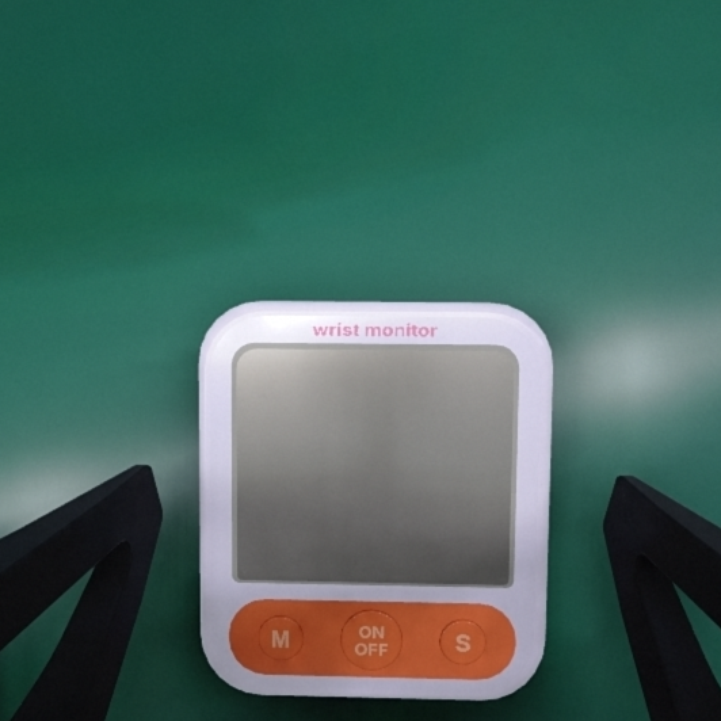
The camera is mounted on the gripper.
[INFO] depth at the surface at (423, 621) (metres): 0.11
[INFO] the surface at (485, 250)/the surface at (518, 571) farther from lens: surface at (485, 250)
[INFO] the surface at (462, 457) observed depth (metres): 0.11
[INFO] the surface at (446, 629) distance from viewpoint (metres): 0.11
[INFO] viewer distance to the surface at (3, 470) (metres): 0.14
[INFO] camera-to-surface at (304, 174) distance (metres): 0.15
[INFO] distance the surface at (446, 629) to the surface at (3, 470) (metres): 0.11
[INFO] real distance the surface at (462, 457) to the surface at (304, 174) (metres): 0.08
